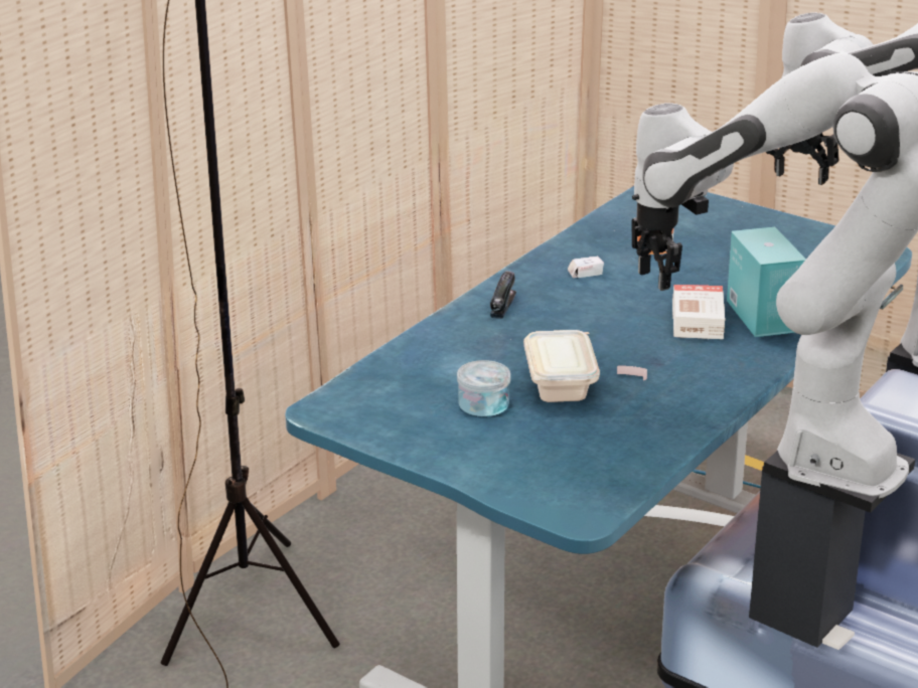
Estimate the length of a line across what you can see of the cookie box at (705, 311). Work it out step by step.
Real size ≈ 10.2 cm
Edges: (673, 311), (724, 311)
Size in pixels = 724 - 673 = 51 px
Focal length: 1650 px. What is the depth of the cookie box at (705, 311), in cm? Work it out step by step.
Depth = focal length * real size / size in pixels = 1650 * 10.2 / 51 = 330.0 cm
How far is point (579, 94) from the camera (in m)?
4.36
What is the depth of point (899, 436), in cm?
296.8
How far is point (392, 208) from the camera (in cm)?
403.8
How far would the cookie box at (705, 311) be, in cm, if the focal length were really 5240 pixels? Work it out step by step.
Depth = focal length * real size / size in pixels = 5240 * 10.2 / 51 = 1048.0 cm
